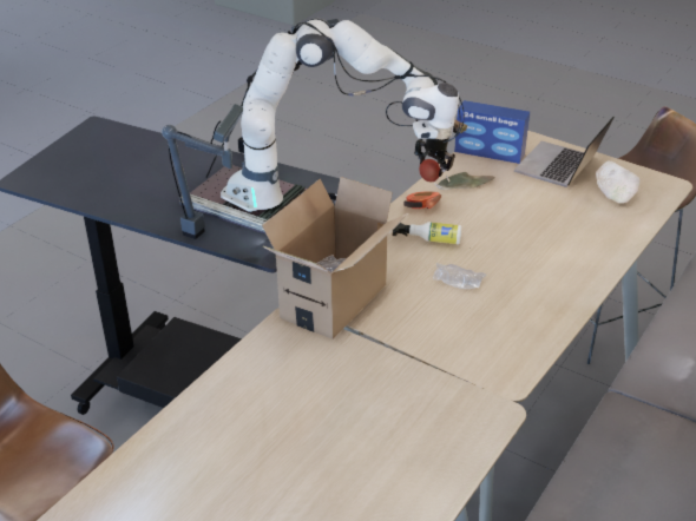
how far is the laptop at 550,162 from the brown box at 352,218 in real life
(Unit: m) 1.11
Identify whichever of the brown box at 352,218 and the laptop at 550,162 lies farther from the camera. laptop
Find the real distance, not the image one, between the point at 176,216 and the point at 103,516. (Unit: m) 1.24
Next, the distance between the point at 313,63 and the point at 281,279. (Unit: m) 0.69
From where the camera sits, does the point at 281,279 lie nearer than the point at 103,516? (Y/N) N
